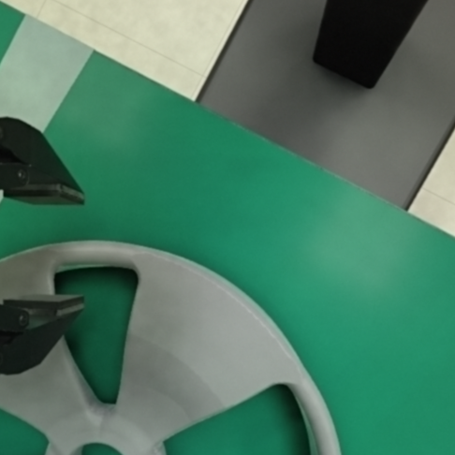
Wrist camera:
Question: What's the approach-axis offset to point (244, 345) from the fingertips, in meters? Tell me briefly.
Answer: 0.03 m from the fingertips.

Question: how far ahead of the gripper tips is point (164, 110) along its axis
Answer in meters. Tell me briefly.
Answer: It's 0.07 m.

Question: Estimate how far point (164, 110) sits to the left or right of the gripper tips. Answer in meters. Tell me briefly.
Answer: About 0.03 m to the right.

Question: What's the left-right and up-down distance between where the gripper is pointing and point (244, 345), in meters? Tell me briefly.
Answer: 0.09 m to the right and 0.05 m down, roughly.

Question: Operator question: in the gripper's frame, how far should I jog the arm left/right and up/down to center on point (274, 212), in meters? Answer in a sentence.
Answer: Move the gripper 0.10 m to the right and 0.03 m up.

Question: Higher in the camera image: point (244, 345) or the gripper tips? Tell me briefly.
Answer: In the camera image, the gripper tips appear higher than point (244, 345).

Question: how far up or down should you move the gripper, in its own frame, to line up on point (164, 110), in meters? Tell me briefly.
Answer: 0.10 m up in the tool frame.

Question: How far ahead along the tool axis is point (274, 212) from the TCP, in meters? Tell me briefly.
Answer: Close to 0.07 m.

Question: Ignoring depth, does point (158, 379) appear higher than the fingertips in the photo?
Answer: No.

